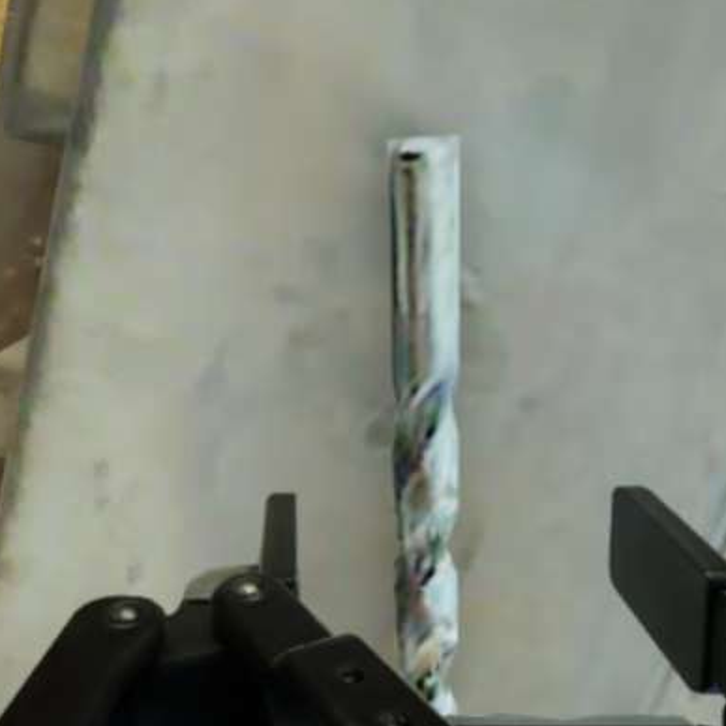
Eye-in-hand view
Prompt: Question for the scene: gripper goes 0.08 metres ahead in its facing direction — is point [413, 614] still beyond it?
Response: no

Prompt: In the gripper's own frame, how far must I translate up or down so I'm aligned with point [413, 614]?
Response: 0.048 metres down

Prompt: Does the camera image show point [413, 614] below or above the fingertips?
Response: below

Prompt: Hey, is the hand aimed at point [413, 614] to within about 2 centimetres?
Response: no

